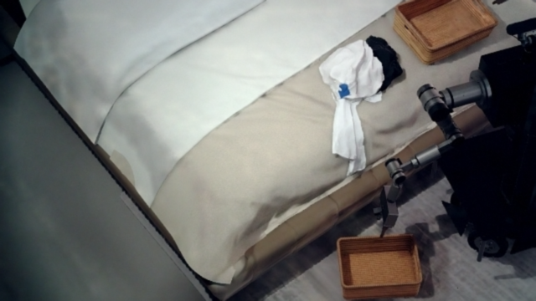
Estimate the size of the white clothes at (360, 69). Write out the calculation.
True size ≈ 23.6 cm
Edges: (332, 89), (377, 58)
Size in the image = √((377 − 332)² + (89 − 58)²) = 55 px
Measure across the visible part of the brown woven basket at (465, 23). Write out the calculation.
True size ≈ 41.6 cm
Edges: (402, 39), (483, 3)
Size in the image = √((483 − 402)² + (39 − 3)²) = 89 px
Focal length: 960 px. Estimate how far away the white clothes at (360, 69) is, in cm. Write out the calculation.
Depth = focal length × true size ÷ size in the image = 960 × 23.6 ÷ 55 = 411.9 cm
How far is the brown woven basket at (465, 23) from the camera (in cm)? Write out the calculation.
Depth = focal length × true size ÷ size in the image = 960 × 41.6 ÷ 89 = 448.7 cm
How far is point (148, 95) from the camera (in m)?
4.229
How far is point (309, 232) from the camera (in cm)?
406.1
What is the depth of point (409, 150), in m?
4.265
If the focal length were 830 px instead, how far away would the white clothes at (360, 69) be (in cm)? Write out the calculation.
Depth = focal length × true size ÷ size in the image = 830 × 23.6 ÷ 55 = 356.1 cm
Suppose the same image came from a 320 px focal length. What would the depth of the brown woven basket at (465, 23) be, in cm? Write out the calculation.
Depth = focal length × true size ÷ size in the image = 320 × 41.6 ÷ 89 = 149.6 cm
